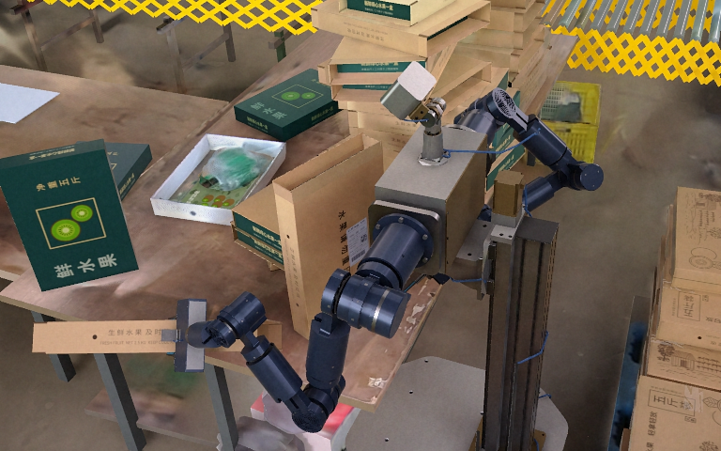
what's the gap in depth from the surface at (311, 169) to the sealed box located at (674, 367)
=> ~0.30 m.
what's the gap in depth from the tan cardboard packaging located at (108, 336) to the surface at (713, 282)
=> ~0.60 m.
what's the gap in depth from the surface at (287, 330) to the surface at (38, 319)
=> ~0.70 m.
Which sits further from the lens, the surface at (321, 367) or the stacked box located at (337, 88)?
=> The stacked box located at (337, 88).
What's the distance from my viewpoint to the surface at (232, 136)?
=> ~2.98 m.
